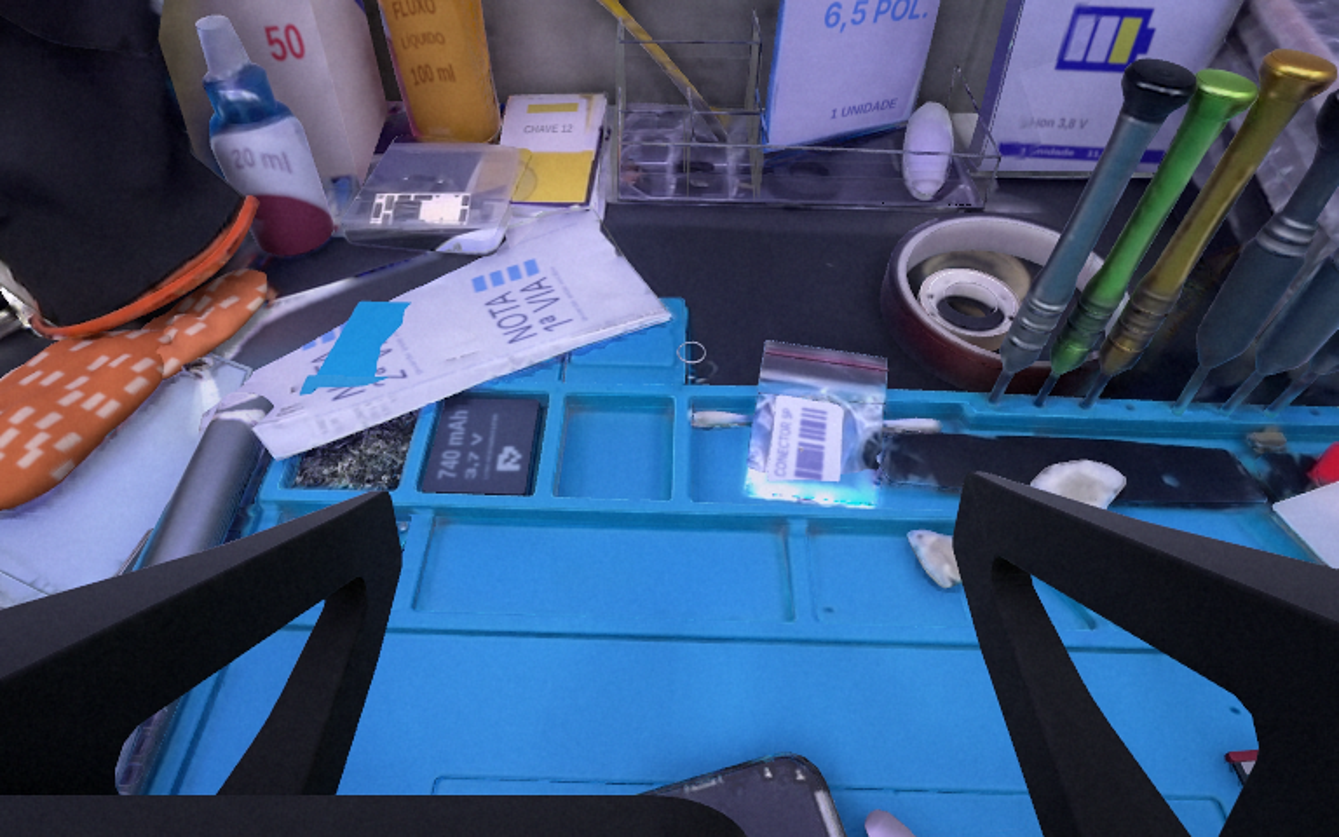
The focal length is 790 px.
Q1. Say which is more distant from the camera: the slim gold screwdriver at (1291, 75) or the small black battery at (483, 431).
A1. the small black battery

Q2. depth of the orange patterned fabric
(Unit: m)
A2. 0.242 m

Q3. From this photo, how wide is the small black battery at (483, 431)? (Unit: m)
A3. 0.032 m

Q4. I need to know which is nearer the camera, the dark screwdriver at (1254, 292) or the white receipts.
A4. the dark screwdriver

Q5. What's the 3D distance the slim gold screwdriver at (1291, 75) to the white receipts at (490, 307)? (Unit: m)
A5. 0.239 m

